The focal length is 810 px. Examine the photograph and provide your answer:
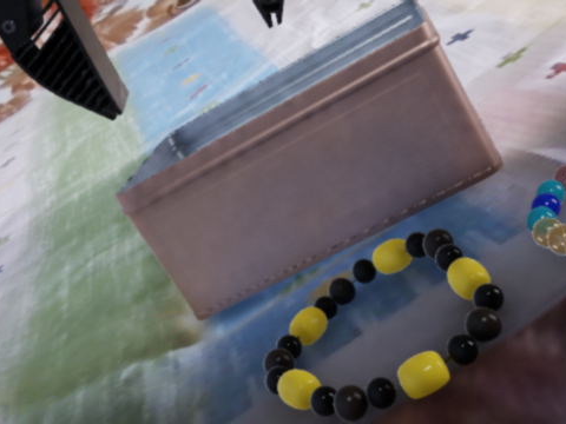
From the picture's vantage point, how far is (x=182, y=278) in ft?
1.152

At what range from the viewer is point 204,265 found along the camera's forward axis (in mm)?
348

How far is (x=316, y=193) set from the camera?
1.087ft

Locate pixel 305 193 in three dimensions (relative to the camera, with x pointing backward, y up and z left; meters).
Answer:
(-0.332, 0.007, -0.009)

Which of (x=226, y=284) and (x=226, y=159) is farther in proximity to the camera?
(x=226, y=284)

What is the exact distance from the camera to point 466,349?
0.723 ft

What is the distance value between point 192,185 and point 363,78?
83 mm

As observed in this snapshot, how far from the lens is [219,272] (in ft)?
1.142

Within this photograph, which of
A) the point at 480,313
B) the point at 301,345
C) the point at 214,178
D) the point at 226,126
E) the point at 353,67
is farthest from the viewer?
the point at 226,126

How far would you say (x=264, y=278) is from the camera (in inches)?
13.68

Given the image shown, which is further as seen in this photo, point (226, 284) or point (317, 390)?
point (226, 284)

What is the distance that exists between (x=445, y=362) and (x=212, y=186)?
0.468ft

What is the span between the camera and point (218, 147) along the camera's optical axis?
32.9 centimetres

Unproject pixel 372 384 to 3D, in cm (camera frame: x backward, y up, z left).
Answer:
(-22.6, -4.8, -2.5)

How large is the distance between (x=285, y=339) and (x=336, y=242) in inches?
3.00

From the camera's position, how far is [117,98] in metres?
0.299

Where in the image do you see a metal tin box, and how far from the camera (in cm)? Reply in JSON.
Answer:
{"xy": [212, 226], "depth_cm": 34.1}
